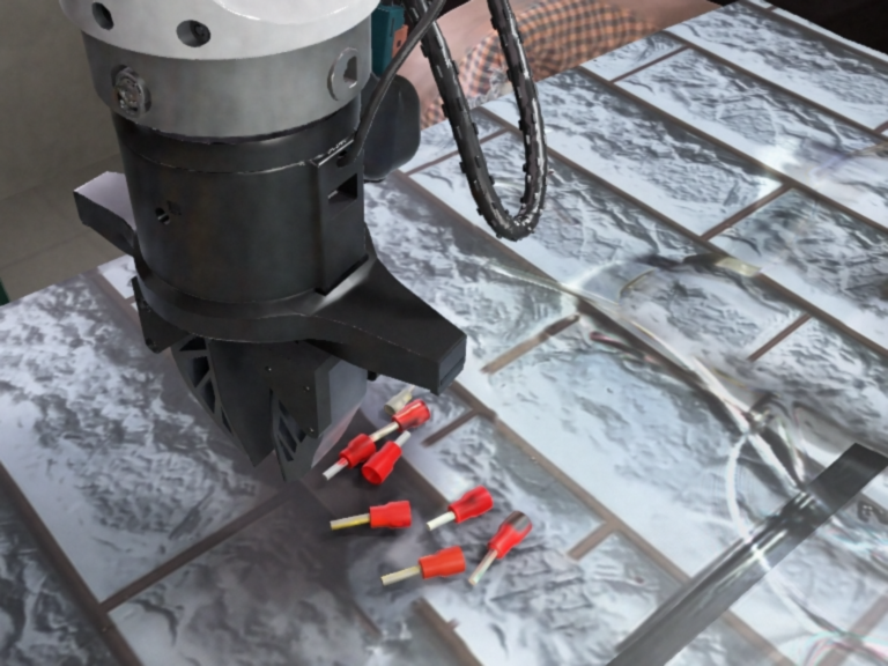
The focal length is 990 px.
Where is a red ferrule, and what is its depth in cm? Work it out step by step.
Location: (384, 457)
Edges: (367, 479), (408, 431)
Span in pixels = √((408 - 367)² + (479 - 431)²) = 63 px
True span ≈ 2.8 cm
Distance = focal length · true span / span in pixels = 990 · 2.8 / 63 = 44.0 cm
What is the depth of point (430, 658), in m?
0.36
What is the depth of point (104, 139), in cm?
197.4
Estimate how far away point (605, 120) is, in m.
0.65
